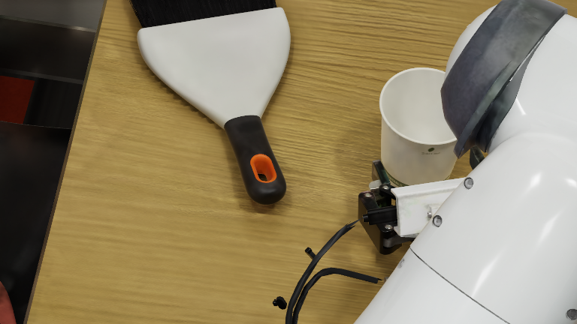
The point at (x=12, y=190) is at a depth of 2.5 m.
The point at (x=176, y=321) is at a depth of 2.1 m.
The point at (x=384, y=151) is at a depth of 2.1 m.
The point at (x=5, y=207) is at a depth of 2.5 m.
The point at (x=209, y=209) is at a depth of 2.1 m.
